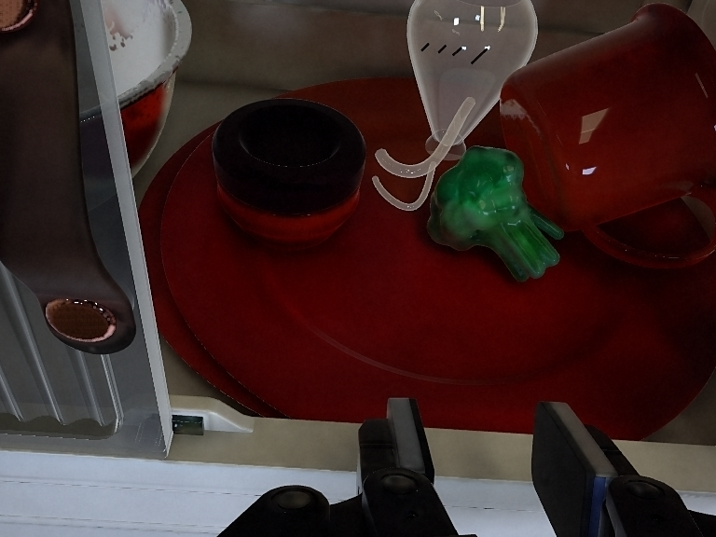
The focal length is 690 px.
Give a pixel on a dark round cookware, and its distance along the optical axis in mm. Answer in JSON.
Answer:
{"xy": [277, 152], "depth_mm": 299}

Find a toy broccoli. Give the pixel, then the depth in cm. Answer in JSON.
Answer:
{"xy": [473, 194], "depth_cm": 28.8}

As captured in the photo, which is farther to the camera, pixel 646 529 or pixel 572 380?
pixel 572 380

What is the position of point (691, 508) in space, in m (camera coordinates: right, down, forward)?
(0.105, 0.076, 0.218)

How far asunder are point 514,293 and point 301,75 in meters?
0.197

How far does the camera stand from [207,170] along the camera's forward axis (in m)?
0.332

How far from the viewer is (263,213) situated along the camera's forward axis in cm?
28.8

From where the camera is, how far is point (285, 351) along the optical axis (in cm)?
26.2

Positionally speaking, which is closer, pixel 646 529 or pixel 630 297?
pixel 646 529

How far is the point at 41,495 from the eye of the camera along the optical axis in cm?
21.7

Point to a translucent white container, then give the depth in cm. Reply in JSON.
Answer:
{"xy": [482, 53], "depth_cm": 30.2}

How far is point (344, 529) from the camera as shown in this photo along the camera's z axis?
0.115 meters

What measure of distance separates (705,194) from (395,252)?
13.6 cm

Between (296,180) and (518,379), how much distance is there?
118mm

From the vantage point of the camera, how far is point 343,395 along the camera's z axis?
0.249 metres

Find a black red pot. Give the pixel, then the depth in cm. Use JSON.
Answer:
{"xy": [311, 231], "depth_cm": 29.7}

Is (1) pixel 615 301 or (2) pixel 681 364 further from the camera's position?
(1) pixel 615 301

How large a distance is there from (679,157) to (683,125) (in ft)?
0.043

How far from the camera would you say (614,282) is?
318 millimetres

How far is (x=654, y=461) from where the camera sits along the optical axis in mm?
216

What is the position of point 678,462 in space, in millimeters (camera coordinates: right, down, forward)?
(101, 61, 217)
